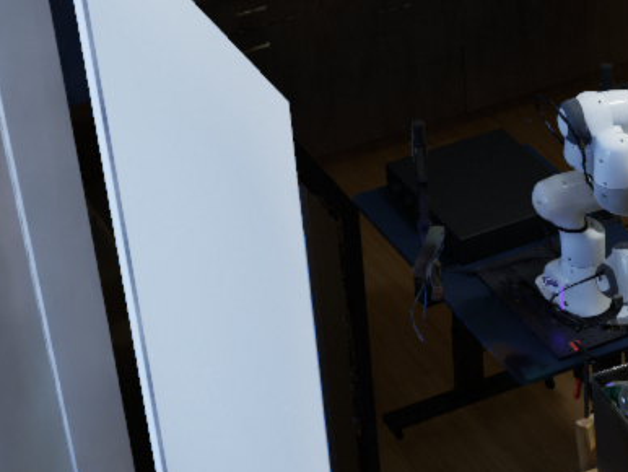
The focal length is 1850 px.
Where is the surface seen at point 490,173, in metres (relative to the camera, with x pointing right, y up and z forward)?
(0.494, 0.175, 5.175)

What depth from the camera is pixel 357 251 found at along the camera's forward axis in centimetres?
276.0

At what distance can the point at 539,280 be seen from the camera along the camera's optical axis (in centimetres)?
481.7

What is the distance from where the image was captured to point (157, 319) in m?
3.539

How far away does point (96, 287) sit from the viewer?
4.728 m

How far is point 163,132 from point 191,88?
0.255m

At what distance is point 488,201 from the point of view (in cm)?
505.7

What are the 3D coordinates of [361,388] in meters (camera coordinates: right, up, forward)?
(0.075, -0.238, 2.900)

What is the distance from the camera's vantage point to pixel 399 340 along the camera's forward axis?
6067mm

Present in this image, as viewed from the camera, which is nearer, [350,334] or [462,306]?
[350,334]

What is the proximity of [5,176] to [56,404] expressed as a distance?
0.702m

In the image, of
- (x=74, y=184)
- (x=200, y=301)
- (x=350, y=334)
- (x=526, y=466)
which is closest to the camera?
(x=350, y=334)

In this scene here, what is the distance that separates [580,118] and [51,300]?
1.420 meters

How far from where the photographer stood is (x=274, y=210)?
102.30 inches

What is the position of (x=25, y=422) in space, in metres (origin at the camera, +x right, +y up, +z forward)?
(-0.717, -0.463, 4.629)

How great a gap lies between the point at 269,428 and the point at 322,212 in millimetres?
396

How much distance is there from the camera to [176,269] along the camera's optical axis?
3262 millimetres

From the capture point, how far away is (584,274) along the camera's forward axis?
462.8 cm

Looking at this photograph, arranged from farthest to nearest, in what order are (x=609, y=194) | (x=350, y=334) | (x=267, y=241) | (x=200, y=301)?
(x=609, y=194), (x=200, y=301), (x=350, y=334), (x=267, y=241)

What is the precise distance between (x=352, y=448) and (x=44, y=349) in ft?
6.061

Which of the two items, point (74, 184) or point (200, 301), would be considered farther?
point (74, 184)

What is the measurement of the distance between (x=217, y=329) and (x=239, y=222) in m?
0.382

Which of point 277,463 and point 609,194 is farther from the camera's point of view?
point 609,194
